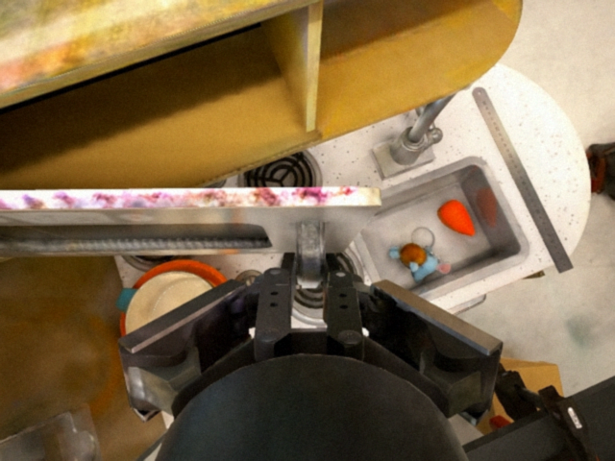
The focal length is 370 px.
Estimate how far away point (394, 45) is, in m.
0.36
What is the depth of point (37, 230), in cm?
25.3
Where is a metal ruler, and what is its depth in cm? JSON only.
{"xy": [510, 158], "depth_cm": 60.5}
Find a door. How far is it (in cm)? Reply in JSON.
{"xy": [329, 220], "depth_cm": 19.6}
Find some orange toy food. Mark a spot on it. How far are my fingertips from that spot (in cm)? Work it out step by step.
Where the fingertips would meet: pixel (308, 270), depth ~ 21.6 cm
Orange toy food: pixel (451, 208), depth ~ 63.6 cm
Forward = object depth - fingertip depth = 63.6 - 21.6 = 42.0 cm
Right of the fingertips ~ 24.7 cm
Down from the fingertips ~ -6.1 cm
Straight-line distance = sqrt(forward**2 + right**2 + down**2) = sqrt(42.0**2 + 24.7**2 + (-6.1)**2) = 49.1 cm
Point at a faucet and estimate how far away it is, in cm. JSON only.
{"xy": [428, 112], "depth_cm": 45.3}
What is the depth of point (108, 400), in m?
0.42
